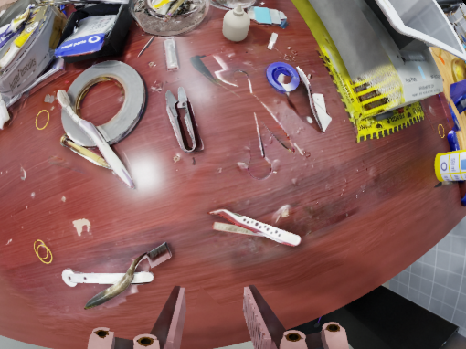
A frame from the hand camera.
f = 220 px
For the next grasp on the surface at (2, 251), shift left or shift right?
Left!

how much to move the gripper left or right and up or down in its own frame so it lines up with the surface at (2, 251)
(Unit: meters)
Move the gripper 0.402 m to the left and 0.053 m down.

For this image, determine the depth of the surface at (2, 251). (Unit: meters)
It's roughly 0.272 m from the lens.

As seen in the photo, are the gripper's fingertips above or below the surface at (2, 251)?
The gripper's fingertips appear below the surface at (2, 251) in the photo.

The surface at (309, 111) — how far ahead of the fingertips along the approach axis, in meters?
The surface at (309, 111) is 0.147 m ahead.

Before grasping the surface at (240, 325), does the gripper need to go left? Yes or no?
No.

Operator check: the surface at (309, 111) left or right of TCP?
I'd say right.

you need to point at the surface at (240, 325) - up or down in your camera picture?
Down in the wrist-cam view.

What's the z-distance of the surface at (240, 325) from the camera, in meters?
About 0.271 m from the camera.

